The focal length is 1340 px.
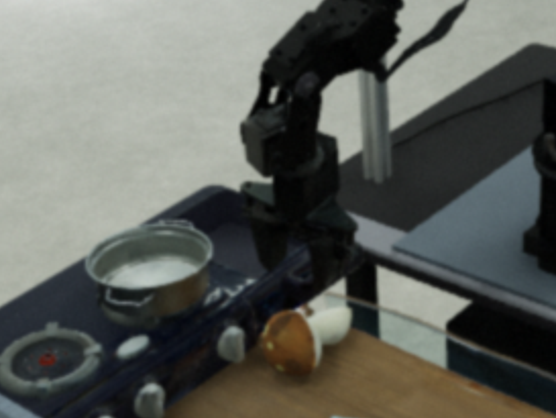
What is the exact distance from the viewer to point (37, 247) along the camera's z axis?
260.7 cm

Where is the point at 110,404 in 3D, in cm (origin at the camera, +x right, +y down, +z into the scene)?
(-12.3, 14.4, 97.9)

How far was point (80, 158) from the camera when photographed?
292.8cm

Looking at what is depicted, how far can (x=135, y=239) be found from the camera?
1.096 m

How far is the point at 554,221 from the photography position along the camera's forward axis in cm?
111.2

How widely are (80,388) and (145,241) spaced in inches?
6.39

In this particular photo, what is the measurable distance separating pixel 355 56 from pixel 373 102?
0.354 m

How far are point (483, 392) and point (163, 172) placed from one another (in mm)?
1876

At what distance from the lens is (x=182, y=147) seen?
2.928 metres

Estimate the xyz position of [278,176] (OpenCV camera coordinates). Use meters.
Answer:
(0.000, -0.024, 0.985)

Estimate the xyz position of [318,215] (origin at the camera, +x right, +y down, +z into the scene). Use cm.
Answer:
(3.0, 0.5, 99.5)

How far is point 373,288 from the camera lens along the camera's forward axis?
4.625ft

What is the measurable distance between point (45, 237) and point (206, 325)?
1642 mm

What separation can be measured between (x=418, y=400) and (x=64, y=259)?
1630 millimetres

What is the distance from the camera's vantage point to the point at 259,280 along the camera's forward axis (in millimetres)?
1095

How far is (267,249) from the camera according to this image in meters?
1.036

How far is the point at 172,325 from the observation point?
1044mm
